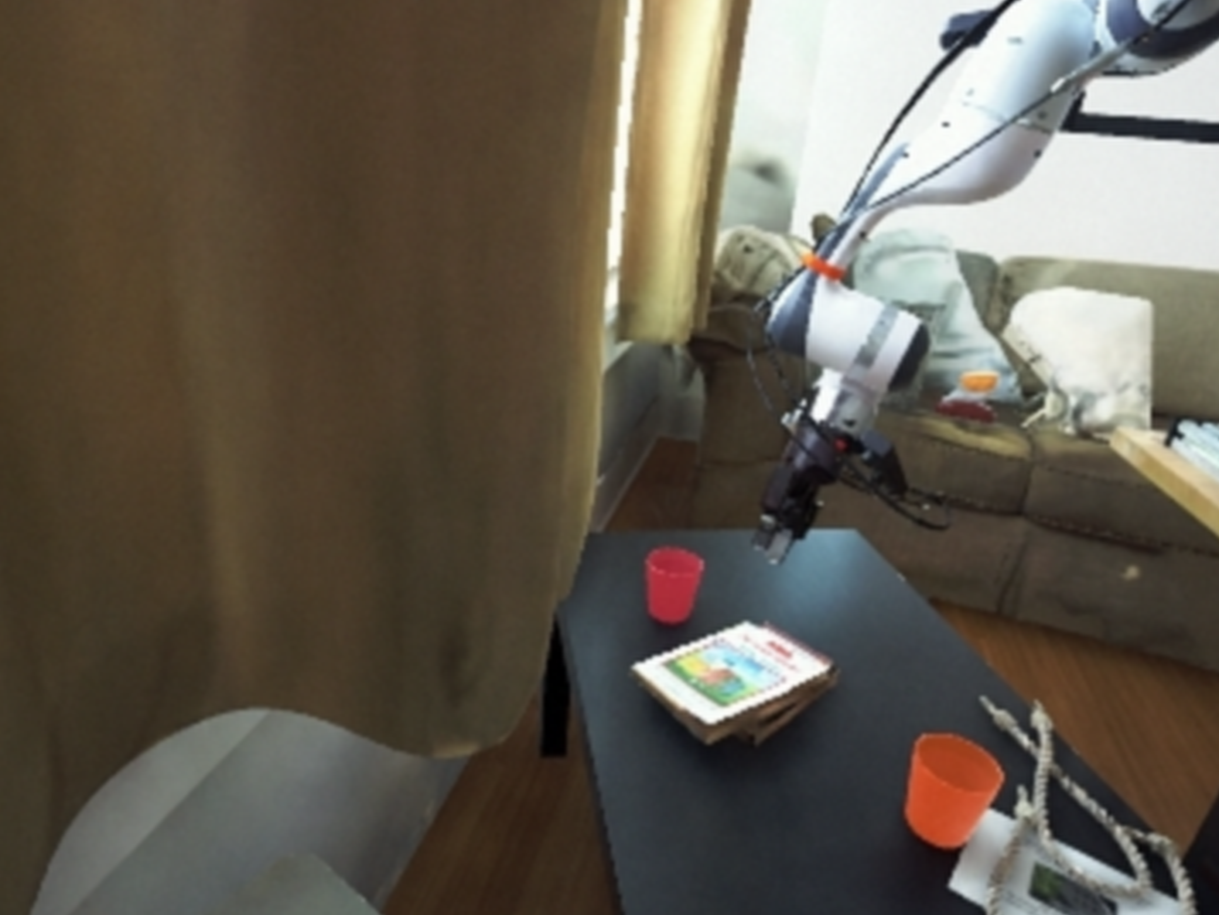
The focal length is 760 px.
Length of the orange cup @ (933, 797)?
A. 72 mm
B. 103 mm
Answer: B
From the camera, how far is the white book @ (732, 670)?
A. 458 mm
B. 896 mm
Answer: B
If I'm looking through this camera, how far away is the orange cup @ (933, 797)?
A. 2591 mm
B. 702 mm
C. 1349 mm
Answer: B
